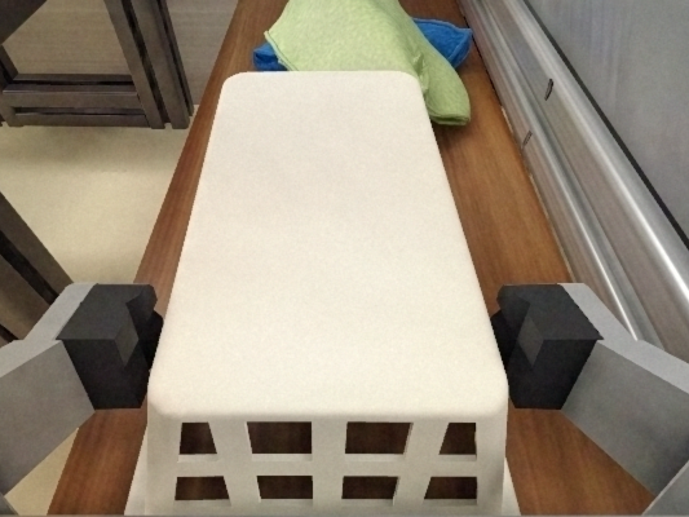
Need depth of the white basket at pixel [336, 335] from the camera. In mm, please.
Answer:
That's 76 millimeters.
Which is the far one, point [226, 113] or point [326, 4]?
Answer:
It would be point [326, 4].
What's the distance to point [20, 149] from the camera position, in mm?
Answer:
That's 406 millimeters.
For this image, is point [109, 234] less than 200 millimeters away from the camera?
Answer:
No.
